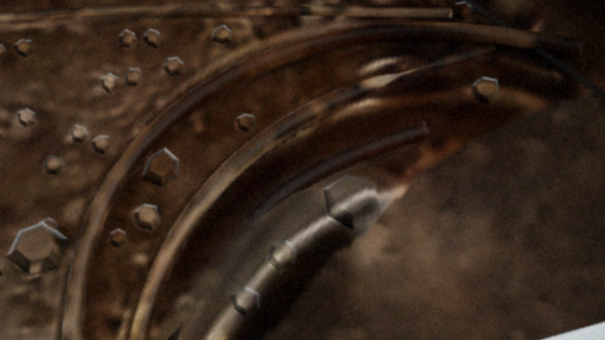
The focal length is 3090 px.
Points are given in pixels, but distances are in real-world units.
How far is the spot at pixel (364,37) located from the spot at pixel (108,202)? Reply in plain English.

9.7 cm or so.

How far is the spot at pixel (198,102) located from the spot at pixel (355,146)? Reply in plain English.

5.2 cm or so.

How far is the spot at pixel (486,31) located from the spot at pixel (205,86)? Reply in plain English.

9.1 cm or so.

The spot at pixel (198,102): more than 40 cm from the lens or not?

yes

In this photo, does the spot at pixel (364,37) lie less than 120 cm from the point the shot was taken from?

yes

